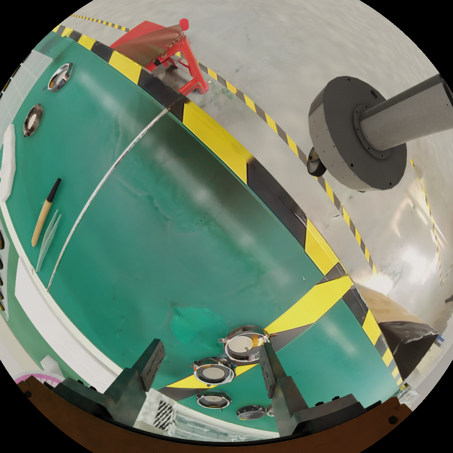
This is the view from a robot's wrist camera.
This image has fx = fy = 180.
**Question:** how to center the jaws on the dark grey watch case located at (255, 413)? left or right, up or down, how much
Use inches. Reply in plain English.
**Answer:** Just 2.2 inches right and 8.0 inches down.

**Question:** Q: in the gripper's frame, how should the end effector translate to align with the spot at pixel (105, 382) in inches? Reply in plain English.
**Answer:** 7.4 inches left and 6.8 inches down.

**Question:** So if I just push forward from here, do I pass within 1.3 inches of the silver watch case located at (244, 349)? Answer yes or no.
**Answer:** No.

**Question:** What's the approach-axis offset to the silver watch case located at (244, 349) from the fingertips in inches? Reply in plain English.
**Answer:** About 2.0 inches.

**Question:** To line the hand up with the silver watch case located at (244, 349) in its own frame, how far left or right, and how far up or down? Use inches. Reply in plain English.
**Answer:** It's 1.2 inches right and 1.6 inches down.

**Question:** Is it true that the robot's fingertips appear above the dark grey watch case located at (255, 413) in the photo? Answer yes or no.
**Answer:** Yes.

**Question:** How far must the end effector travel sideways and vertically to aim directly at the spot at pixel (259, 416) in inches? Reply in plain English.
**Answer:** Roughly 2.5 inches right and 8.7 inches down.

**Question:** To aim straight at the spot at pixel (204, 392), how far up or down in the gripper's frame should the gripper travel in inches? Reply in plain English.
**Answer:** Approximately 5.0 inches down.

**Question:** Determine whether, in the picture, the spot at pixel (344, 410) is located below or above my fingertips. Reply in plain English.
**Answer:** In the picture, the spot at pixel (344, 410) is below the fingertips.

